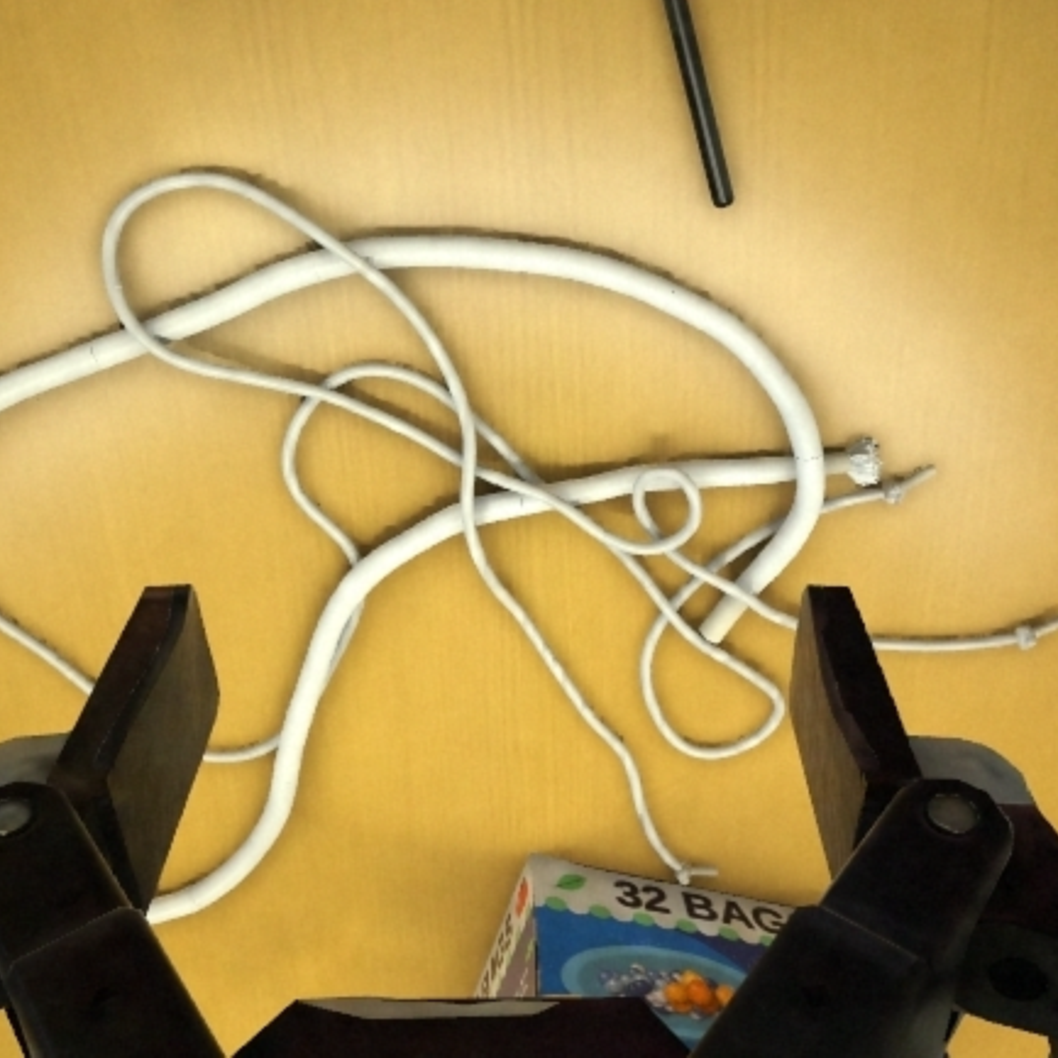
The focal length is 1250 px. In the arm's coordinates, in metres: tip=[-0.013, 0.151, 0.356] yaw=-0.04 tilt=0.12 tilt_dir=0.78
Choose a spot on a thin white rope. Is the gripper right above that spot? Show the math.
Thin white rope: pixel (470, 443)
Where the gripper would land: (466, 107)
Offset right in the picture ≈ -0.003 m
Offset up in the picture ≈ -0.148 m
Picture right, in the arm's axes = (cos(yaw), sin(yaw)) = (cos(-0.04), sin(-0.04)) = (0.999, -0.040)
Picture up, in the arm's axes = (-sin(yaw), cos(yaw)) = (0.040, 0.999)
Move = offset right * picture right + offset up * picture up = -0.003 * (0.999, -0.040) + (-0.148) * (0.040, 0.999) = (-0.009, -0.148) m
New position = tip + move = (-0.013, 0.151) + (-0.009, -0.148) = (-0.022, 0.003) m
Distance to move = sqrt((-0.009)^2 + (-0.148)^2) = 0.148 m
Lined up (within 0.02 m)? 0.148 >= 0.02, so no
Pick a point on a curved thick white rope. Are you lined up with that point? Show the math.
Curved thick white rope: pixel (585, 267)
Where the gripper would land: (466, 107)
Offset right in the picture ≈ 0.052 m
Offset up in the picture ≈ -0.068 m
Picture right, in the arm's axes = (cos(yaw), sin(yaw)) = (cos(-0.04), sin(-0.04)) = (0.999, -0.040)
Picture up, in the arm's axes = (-sin(yaw), cos(yaw)) = (0.040, 0.999)
Move = offset right * picture right + offset up * picture up = 0.052 * (0.999, -0.040) + (-0.068) * (0.040, 0.999) = (0.049, -0.070) m
New position = tip + move = (-0.013, 0.151) + (0.049, -0.070) = (0.036, 0.081) m
Distance to move = sqrt(0.049^2 + (-0.070)^2) = 0.085 m
Lined up (within 0.02 m)? 0.085 >= 0.02, so no
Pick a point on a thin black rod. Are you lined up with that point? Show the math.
Thin black rod: pixel (692, 89)
Where the gripper would land: (466, 107)
Offset right in the picture ≈ 0.097 m
Offset up in the picture ≈ 0.009 m
Picture right, in the arm's axes = (cos(yaw), sin(yaw)) = (cos(-0.04), sin(-0.04)) = (0.999, -0.040)
Picture up, in the arm's axes = (-sin(yaw), cos(yaw)) = (0.040, 0.999)
Move = offset right * picture right + offset up * picture up = 0.097 * (0.999, -0.040) + 0.009 * (0.040, 0.999) = (0.097, 0.005) m
New position = tip + move = (-0.013, 0.151) + (0.097, 0.005) = (0.084, 0.156) m
Distance to move = sqrt(0.097^2 + 0.005^2) = 0.097 m
Lined up (within 0.02 m)? 0.097 >= 0.02, so no
